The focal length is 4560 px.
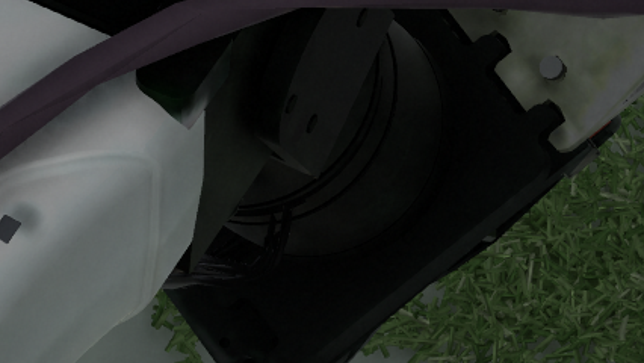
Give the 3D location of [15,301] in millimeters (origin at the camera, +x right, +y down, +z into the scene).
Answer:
(-52, 20, 776)

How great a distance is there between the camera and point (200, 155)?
2.671 feet

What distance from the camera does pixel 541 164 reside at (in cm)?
98.3

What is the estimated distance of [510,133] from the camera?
3.235 feet

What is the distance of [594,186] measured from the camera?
3.882ft

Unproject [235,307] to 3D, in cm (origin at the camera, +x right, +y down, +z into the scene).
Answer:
(-1.9, 2.8, 100.0)

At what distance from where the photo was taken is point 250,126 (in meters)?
0.840

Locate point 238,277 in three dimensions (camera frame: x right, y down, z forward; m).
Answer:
(-0.017, 0.020, 0.927)

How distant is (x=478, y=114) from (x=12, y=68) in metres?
0.211

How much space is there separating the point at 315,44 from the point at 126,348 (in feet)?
1.176

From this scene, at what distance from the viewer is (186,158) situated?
2.649ft

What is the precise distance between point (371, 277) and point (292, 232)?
0.037 metres

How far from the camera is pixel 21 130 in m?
0.780

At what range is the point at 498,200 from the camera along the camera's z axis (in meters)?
0.984

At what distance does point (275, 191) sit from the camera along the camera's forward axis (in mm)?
927
